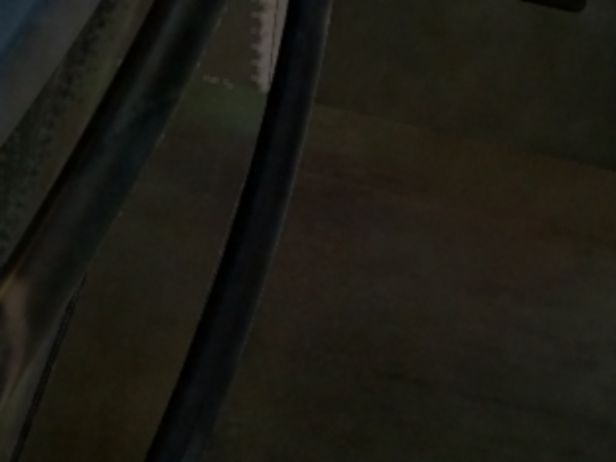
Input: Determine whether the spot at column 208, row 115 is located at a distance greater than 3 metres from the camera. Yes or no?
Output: no
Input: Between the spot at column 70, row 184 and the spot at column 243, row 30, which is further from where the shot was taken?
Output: Checking the spot at column 243, row 30 against the spot at column 70, row 184, the farther from the camera turns out to be the spot at column 243, row 30.
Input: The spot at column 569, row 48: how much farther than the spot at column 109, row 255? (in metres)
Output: The front-to-back separation from the spot at column 109, row 255 back to the spot at column 569, row 48 is 0.47 metres.
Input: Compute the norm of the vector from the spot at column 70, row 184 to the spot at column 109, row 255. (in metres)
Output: From the spot at column 70, row 184 to the spot at column 109, row 255 it is 0.38 metres.
